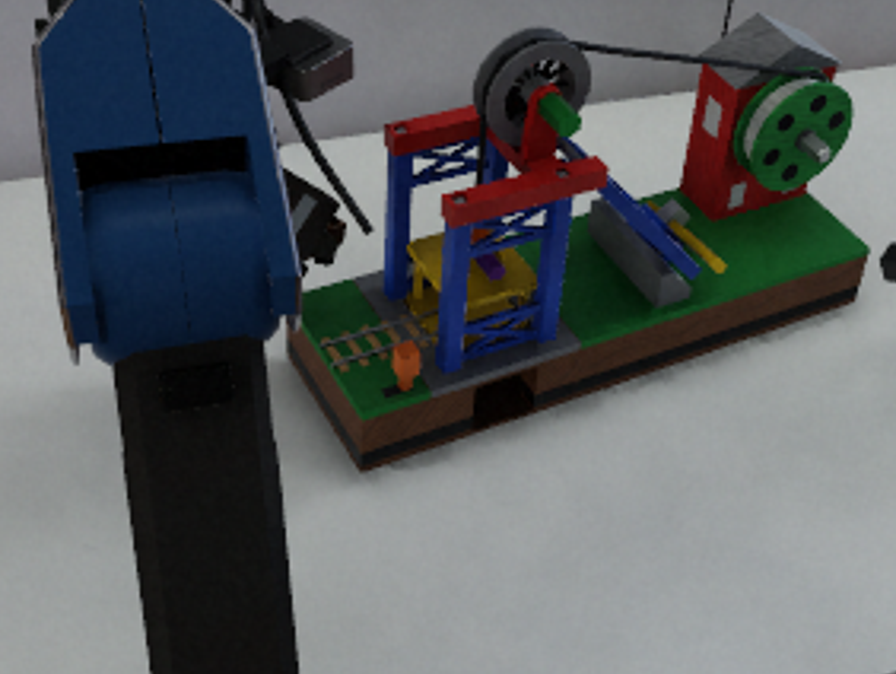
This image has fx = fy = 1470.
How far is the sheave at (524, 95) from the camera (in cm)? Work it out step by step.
Physical size ≈ 6.7 cm
Endpoints: (486, 117), (587, 59)
Size in the image = √((587 − 486)² + (117 − 59)²) = 116 px
Distance from the camera = focal length × physical size ÷ size in the image = 1470 × 6.7 ÷ 116 = 84.9 cm
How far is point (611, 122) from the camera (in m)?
1.214
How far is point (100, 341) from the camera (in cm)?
49.0
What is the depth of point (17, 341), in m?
0.932
